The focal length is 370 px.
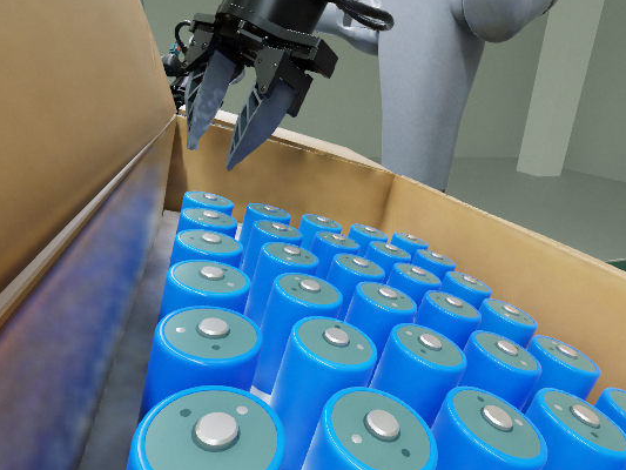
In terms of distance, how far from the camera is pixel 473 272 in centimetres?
34.2

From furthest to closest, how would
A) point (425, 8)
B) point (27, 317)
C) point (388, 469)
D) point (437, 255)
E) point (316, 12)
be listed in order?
point (425, 8) → point (437, 255) → point (316, 12) → point (388, 469) → point (27, 317)

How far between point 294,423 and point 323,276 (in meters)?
0.155

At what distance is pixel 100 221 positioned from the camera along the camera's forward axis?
0.116 m

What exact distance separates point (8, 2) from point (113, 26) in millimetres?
136

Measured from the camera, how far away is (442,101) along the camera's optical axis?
0.702m

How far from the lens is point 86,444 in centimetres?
16.0

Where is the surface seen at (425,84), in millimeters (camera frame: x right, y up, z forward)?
(219, 288, 692)

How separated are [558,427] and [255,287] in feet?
0.590

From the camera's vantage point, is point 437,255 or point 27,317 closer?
point 27,317

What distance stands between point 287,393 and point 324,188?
1.181 ft

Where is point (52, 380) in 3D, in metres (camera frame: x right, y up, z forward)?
(-0.058, -0.033, 0.092)

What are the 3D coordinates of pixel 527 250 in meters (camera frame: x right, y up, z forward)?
(0.179, -0.013, 0.288)

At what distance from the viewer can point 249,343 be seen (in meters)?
0.147

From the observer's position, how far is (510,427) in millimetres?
131

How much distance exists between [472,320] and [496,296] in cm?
10.8

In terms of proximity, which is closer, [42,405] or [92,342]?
[42,405]

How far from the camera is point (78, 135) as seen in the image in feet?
0.391

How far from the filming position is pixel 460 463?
126mm

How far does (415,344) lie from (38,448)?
0.140 metres

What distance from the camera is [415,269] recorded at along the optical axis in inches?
11.05

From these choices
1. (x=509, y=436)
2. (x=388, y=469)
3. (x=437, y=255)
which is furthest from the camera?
(x=437, y=255)

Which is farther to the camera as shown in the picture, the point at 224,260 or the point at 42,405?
the point at 224,260
